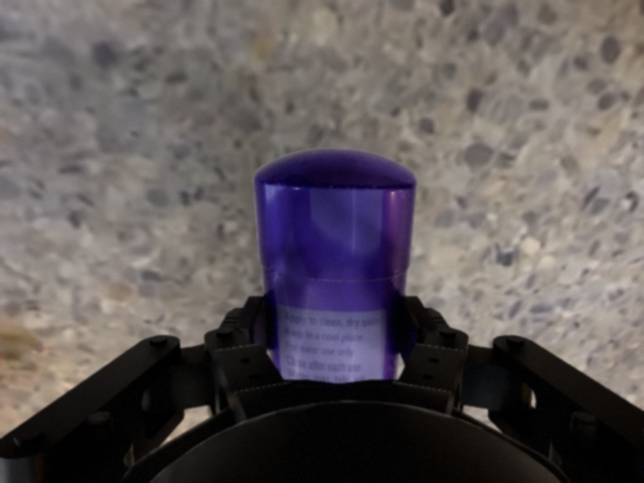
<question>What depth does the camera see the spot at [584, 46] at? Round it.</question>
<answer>The depth is 22 centimeters.</answer>
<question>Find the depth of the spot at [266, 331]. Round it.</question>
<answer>Somewhere near 19 centimeters.</answer>
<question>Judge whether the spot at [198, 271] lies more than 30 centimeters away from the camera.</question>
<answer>No.</answer>
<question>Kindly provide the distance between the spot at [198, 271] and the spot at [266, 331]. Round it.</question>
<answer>Straight line: 6 centimeters.</answer>
